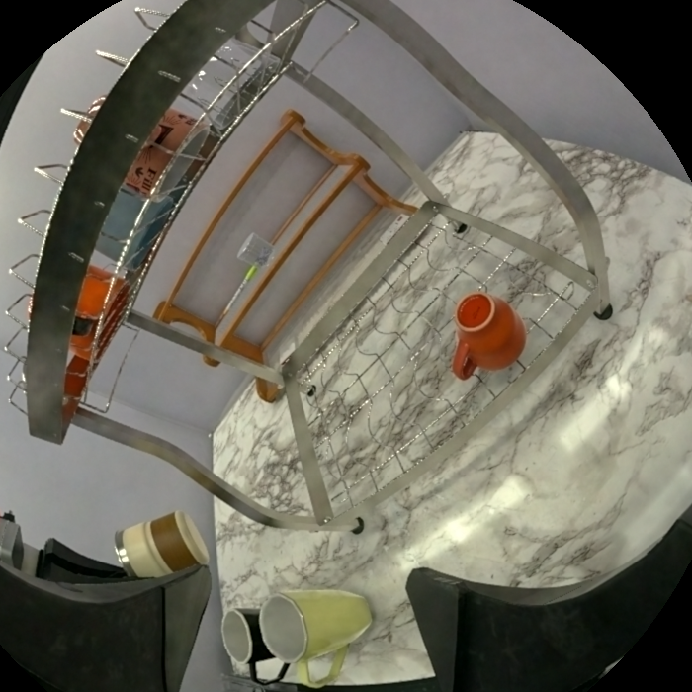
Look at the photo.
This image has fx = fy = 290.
Q: in the gripper's own frame, how should the end effector translate to align with the metal dish rack at [101, 170] in mm? Count left and up as positive.
Answer: (84, 162)
Q: in the gripper's own frame, how should the end effector translate to align with the small red cup at [489, 329] in mm? Count left and up as positive.
Answer: (-139, 82)
Q: in the gripper's own frame, how should the end effector translate to align with the spot at pixel [150, 109] in mm? Count left and up as positive.
Answer: (60, 183)
Q: in the gripper's own frame, how should the end effector translate to align with the black cup at [246, 622] in mm? Count left and up as positive.
Answer: (83, -261)
Q: in the gripper's own frame, how should the end effector translate to align with the spot at pixel [530, 333] in mm? Positive means left and up.
Answer: (-235, 75)
